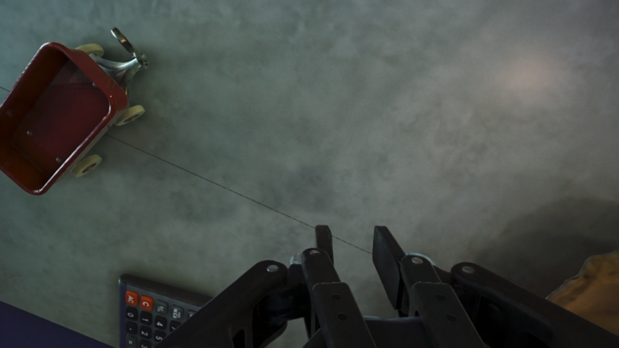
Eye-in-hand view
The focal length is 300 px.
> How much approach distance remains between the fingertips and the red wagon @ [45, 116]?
4.6 centimetres
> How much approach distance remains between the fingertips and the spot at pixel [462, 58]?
3.5 centimetres
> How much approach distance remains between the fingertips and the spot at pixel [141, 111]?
5.4 centimetres
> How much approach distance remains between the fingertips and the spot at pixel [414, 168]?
4.7 centimetres
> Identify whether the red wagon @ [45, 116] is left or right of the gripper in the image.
left
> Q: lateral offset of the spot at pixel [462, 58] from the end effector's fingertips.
7.1 centimetres right
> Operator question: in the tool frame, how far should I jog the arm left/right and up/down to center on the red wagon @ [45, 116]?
19.3 centimetres left / 6.8 centimetres up
